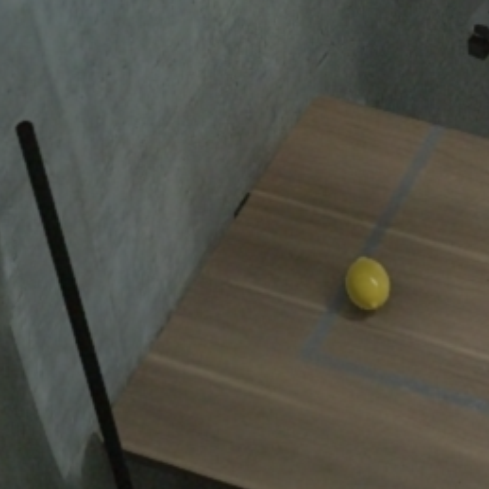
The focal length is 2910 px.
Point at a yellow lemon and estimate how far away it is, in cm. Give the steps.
Position in the image: (365, 291)
Opposite edges: (351, 267), (385, 301)
Apparent size = sqrt((385 - 351)**2 + (301 - 267)**2) = 48 px
True size ~ 6.9 cm
Distance = focal length * true size / apparent size = 2910 * 6.9 / 48 = 418.3 cm
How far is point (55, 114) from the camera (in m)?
3.801
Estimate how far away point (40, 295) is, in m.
3.897
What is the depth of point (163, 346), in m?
4.225
